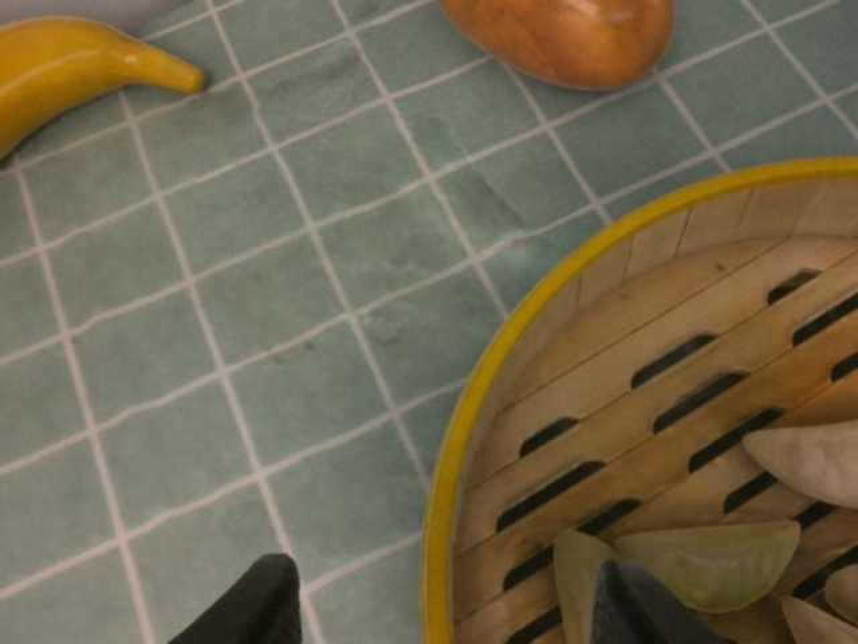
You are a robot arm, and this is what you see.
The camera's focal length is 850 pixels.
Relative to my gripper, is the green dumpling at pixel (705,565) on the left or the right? Right
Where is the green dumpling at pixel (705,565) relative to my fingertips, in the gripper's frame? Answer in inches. 2.4 in right, 1.6 in down, 3.3 in forward
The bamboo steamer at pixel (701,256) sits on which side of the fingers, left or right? Right
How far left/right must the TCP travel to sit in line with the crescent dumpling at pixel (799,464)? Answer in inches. 3.5 in right
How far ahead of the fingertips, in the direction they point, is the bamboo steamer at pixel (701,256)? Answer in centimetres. 15.9 cm
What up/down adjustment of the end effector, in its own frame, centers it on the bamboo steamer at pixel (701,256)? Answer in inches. 0.8 in up
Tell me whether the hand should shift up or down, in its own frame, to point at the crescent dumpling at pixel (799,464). Down
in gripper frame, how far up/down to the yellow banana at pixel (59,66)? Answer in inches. 3.0 in up
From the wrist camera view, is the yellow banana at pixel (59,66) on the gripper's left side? Yes
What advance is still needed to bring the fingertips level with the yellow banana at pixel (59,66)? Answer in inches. 8.9 in
